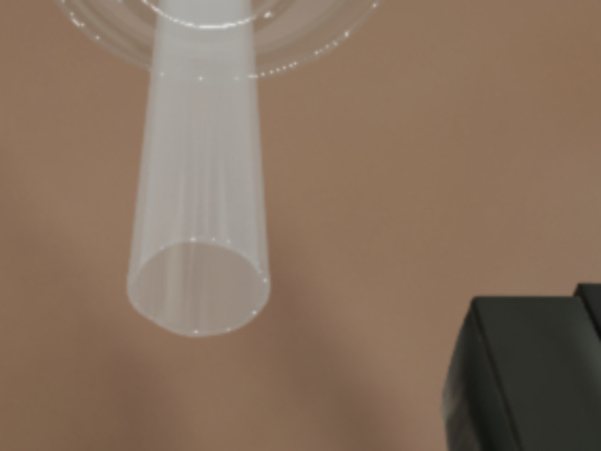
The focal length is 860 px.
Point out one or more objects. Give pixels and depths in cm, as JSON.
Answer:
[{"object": "translucent test tube", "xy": [209, 76], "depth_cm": 12.8}]

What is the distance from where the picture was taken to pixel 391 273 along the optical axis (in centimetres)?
28.3

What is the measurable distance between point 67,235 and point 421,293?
0.116 metres

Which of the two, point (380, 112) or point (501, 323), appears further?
point (380, 112)

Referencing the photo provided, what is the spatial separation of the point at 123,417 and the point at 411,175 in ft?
0.405

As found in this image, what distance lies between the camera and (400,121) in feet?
0.891

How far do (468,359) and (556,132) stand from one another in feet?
0.674

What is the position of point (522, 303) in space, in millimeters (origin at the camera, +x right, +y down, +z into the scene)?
(22, 8, 90)

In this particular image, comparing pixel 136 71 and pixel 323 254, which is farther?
pixel 323 254

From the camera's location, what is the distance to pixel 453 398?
3.58 inches

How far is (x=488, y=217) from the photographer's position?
28.2cm

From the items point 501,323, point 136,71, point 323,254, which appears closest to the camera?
point 501,323

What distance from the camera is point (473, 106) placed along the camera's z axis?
0.897ft

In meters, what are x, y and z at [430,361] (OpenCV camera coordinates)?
(0.042, 0.045, 0.291)

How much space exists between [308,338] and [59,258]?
0.085 m

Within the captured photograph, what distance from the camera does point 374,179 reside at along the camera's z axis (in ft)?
0.902

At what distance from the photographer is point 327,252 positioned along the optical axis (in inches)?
10.96

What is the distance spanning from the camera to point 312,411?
0.953ft
